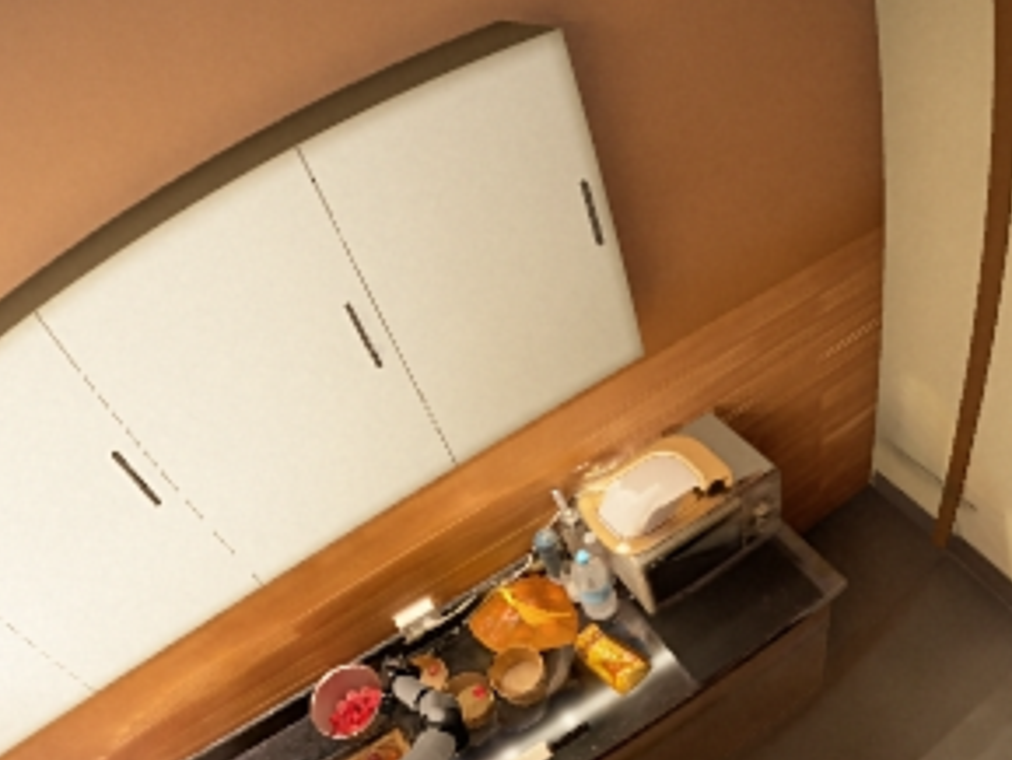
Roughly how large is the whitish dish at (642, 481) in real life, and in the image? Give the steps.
Physical size ≈ 28.2 cm
Edge pixels: (602, 524), (692, 464)
Size in pixels = sqrt((692 - 602)^2 + (524 - 464)^2) = 108 px
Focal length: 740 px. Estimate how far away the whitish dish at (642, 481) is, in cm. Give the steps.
Depth = focal length * physical size / size in pixels = 740 * 28.2 / 108 = 193.2 cm
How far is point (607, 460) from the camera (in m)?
1.99
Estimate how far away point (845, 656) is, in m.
2.42
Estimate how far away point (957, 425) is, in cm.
214.0
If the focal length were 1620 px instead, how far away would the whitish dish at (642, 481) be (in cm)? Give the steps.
Depth = focal length * physical size / size in pixels = 1620 * 28.2 / 108 = 423.0 cm
